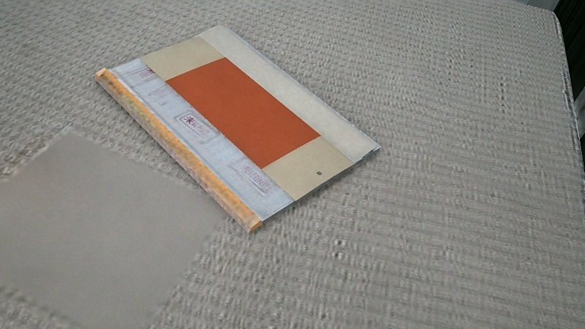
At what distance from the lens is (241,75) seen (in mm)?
525

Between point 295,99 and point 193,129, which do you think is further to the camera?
point 295,99

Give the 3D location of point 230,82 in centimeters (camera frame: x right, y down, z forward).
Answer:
(-5.5, -7.3, 51.4)

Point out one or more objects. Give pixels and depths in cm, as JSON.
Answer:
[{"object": "notebook", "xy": [238, 197], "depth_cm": 42.7}, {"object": "beige orange card", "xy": [299, 147], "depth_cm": 47.0}]

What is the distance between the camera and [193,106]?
0.486 meters

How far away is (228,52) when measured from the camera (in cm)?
54.4

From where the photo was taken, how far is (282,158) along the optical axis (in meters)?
0.458

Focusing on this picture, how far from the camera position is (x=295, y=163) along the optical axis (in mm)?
456

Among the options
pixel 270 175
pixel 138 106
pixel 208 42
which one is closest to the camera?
pixel 270 175

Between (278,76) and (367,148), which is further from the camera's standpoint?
(278,76)

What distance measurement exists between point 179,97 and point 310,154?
0.406ft

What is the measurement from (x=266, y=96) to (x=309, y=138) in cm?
6.1

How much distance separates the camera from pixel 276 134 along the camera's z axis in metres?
0.476

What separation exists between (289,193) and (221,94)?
121mm

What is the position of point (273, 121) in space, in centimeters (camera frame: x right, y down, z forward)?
(-1.6, -3.6, 48.7)

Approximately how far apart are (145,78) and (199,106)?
58mm

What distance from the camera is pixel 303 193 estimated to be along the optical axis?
1.432 feet

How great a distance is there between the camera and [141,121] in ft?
1.537
